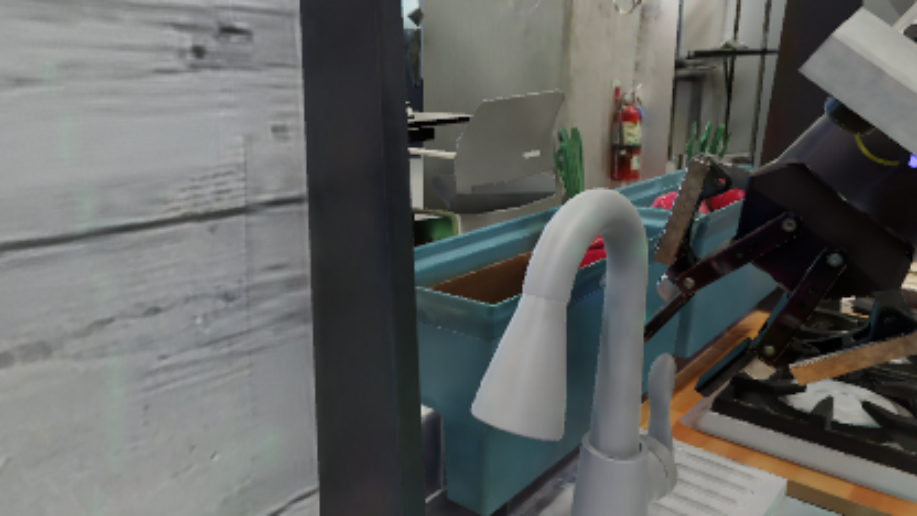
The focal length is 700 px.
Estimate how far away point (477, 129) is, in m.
2.15
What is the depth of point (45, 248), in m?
0.18
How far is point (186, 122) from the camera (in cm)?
20.5
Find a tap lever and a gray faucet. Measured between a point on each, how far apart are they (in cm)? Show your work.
Tap lever: pixel (655, 389), depth ~ 40.2 cm
Gray faucet: pixel (519, 382), depth ~ 27.8 cm
Gap across the image ~ 10.6 cm
Depth gap = 40.2 - 27.8 = 12.4 cm
Total distance = sqrt(gap across the image**2 + depth gap**2) = sqrt(10.6**2 + 12.4**2) = 16.3 cm
